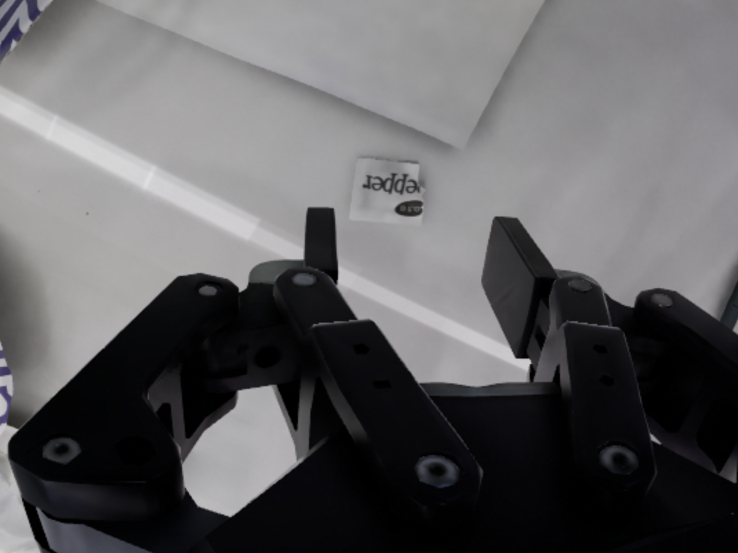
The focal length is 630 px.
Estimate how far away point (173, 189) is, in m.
0.241
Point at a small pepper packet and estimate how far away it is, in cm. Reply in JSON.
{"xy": [373, 179], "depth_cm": 23.4}
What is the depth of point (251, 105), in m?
0.228
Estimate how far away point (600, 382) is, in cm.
8.6
